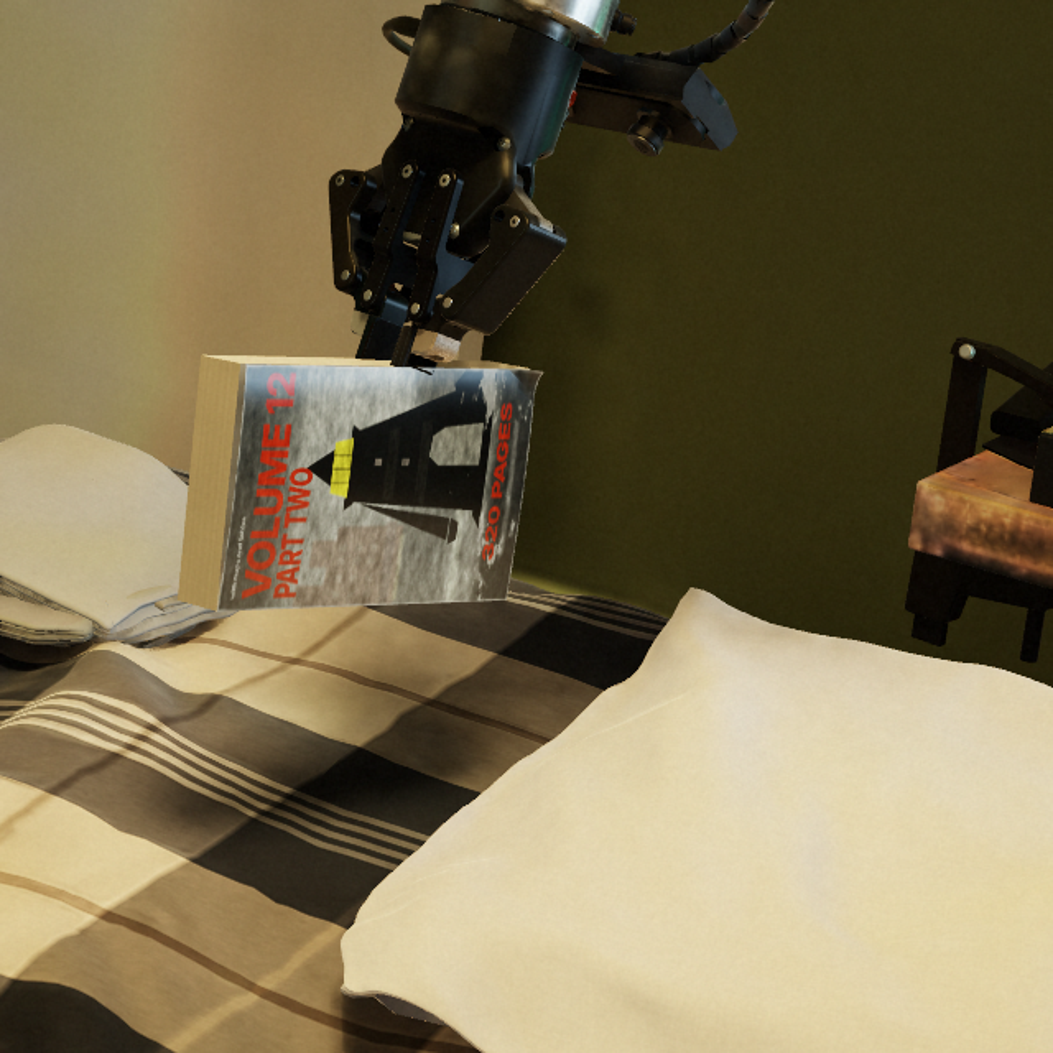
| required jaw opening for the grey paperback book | 0.11 m. |
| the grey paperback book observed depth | 1.72 m. |
